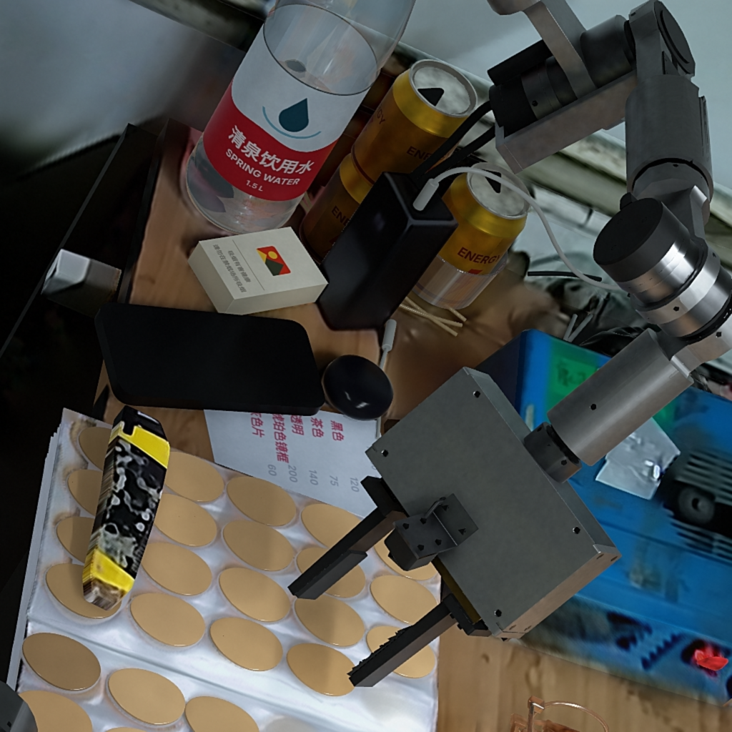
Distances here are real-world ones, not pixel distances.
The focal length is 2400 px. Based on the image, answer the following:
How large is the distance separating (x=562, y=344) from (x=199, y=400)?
0.855 ft

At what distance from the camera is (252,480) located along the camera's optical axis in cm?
159.9

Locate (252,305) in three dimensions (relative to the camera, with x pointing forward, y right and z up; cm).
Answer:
(176.9, -8.3, 4.4)

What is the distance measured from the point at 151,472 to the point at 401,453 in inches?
6.91

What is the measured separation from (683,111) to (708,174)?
5.5 centimetres

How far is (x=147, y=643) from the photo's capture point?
1.48 metres

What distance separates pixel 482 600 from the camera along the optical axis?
1428 mm

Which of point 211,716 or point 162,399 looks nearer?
point 211,716

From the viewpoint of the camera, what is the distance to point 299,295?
1796mm

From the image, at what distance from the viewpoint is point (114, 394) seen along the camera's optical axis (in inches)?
65.45

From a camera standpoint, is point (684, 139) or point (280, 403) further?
point (280, 403)

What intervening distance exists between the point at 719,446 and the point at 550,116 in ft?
0.95

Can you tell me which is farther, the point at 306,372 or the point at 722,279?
the point at 306,372

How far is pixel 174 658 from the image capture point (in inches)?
58.48

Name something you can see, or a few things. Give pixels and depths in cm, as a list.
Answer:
- clear water bottle (250, 160): 176.3 cm
- black phone (171, 364): 169.1 cm
- white cigarette pack (252, 262): 178.0 cm
- black power bank (359, 287): 178.3 cm
- tan lens (320, 666): 152.3 cm

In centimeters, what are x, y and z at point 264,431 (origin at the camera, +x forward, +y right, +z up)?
(170.7, -7.2, -4.6)

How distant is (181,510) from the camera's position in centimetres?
155.3

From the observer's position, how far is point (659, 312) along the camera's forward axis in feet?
4.54
